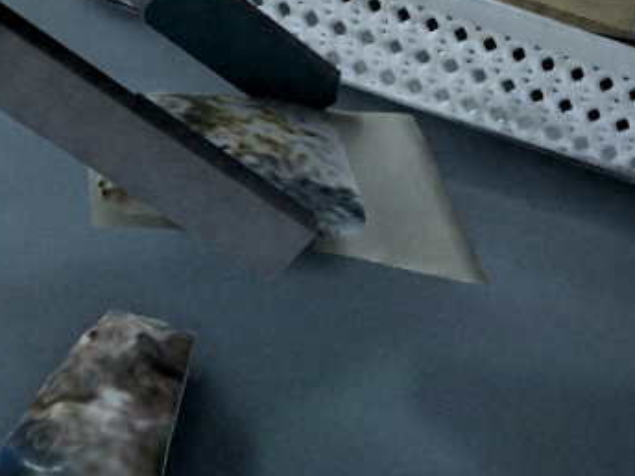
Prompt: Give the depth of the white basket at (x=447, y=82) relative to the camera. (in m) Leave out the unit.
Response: 0.571

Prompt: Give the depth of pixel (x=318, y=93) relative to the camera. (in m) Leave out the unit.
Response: 0.385

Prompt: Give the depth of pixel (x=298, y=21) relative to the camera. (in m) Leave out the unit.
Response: 0.576

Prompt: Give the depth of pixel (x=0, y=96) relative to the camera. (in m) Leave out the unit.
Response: 0.309

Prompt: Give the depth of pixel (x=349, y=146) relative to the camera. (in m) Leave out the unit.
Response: 0.371

